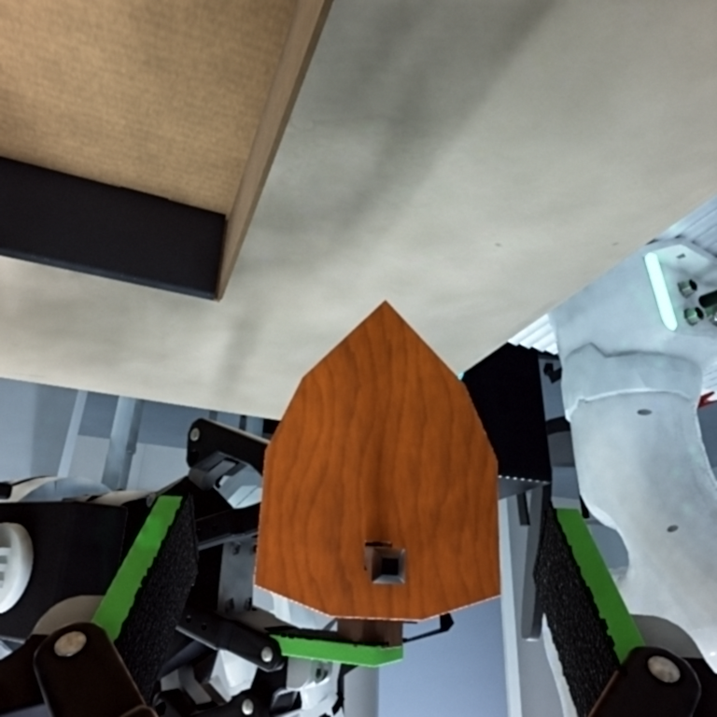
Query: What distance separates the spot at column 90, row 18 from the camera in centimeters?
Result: 23.3
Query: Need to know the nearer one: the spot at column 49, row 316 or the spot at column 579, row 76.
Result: spot at column 579, row 76
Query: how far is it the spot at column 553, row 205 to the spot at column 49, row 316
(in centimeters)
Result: 37.7
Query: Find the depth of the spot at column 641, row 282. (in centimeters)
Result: 55.7
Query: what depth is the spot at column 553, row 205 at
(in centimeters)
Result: 32.8
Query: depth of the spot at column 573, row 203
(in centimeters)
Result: 32.6
